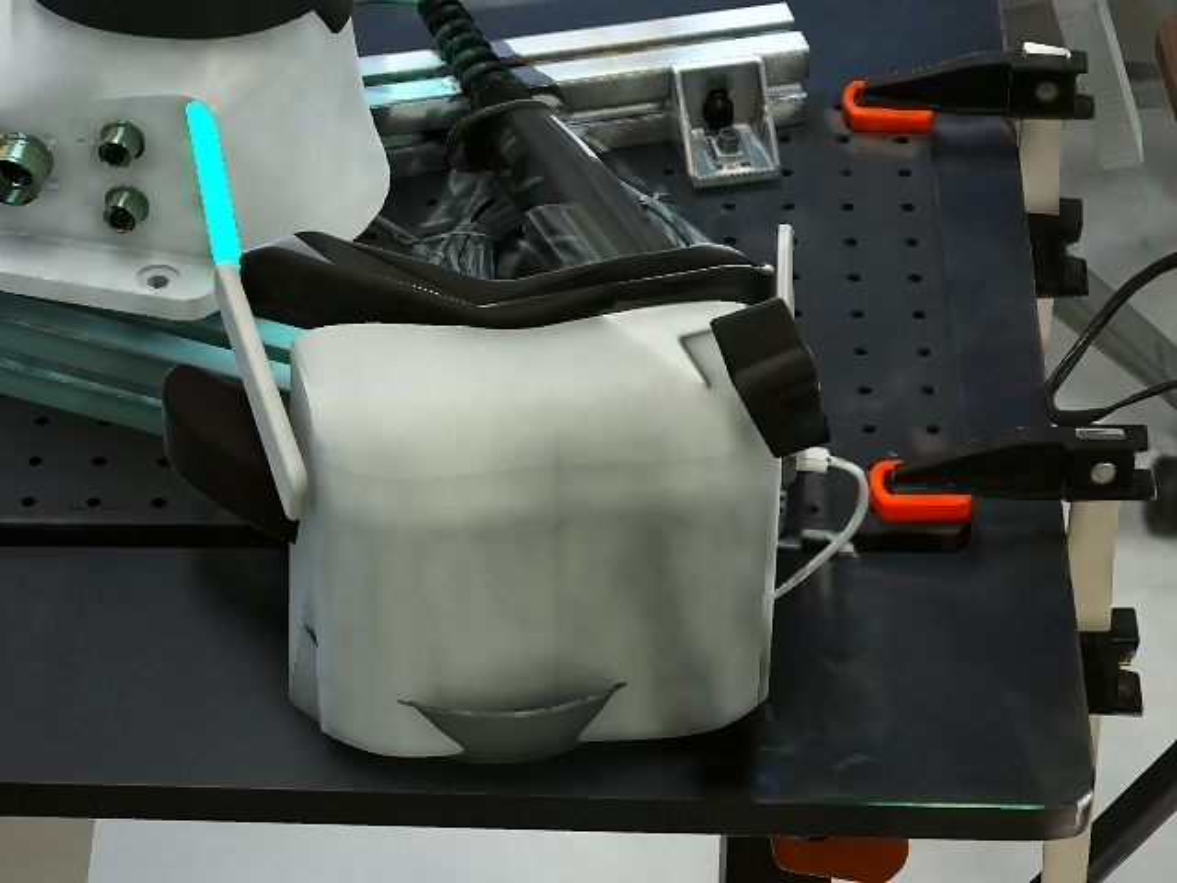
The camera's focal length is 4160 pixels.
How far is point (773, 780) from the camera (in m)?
1.504
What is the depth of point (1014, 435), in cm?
159.5
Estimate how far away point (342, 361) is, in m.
1.450
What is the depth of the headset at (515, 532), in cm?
149.6
